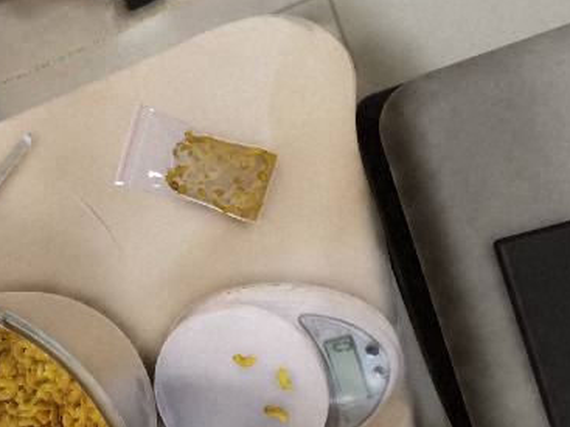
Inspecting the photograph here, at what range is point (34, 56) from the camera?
489 mm

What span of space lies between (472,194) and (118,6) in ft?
1.444

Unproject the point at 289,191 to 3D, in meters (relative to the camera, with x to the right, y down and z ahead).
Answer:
(-0.002, -0.016, 0.274)

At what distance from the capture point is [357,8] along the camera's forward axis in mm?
500

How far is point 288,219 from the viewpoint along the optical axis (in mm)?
276

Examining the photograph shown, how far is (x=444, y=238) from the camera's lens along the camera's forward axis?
34.8 centimetres

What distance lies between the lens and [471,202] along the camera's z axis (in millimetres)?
335

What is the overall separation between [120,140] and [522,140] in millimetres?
289

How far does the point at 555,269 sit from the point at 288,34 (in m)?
0.250

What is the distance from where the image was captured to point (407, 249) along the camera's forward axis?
429mm

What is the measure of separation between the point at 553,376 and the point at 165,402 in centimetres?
27.8

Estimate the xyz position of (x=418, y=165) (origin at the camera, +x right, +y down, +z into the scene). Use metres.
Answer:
(0.096, -0.039, 0.344)

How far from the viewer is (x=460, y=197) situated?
336 mm

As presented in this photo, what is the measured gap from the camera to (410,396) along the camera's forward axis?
290mm
